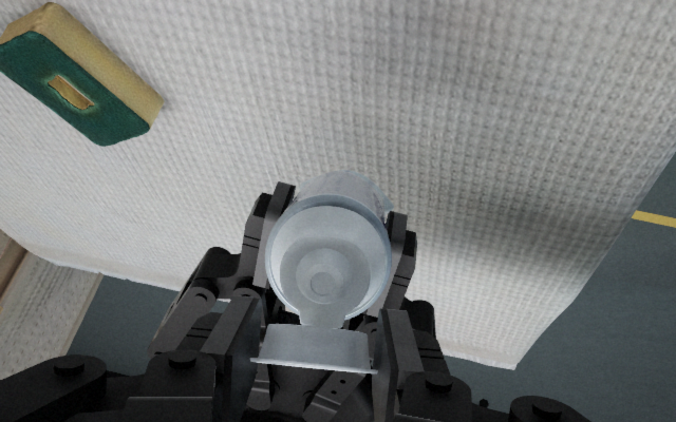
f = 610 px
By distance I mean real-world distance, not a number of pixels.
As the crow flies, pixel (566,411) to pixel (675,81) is 10.9 inches.
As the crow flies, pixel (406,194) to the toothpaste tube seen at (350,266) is 13.3 inches.
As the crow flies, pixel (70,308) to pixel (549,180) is 44.3 inches.
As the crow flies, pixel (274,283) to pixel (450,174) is 11.7 inches.
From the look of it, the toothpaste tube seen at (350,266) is 6.3 inches from the camera.
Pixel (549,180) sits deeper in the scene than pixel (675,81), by 4.0 inches.
